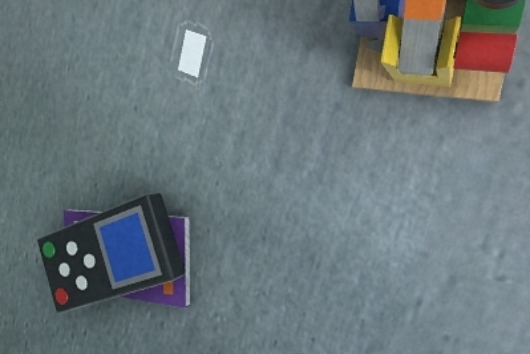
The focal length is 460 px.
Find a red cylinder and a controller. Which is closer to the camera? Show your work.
Red cylinder: pixel (489, 52), depth ≈ 18.3 cm
Controller: pixel (118, 237), depth ≈ 31.9 cm
Depths: 18.3 < 31.9
Closer to the camera: red cylinder
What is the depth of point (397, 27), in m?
0.197
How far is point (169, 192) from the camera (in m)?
0.330
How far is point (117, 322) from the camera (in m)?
0.355
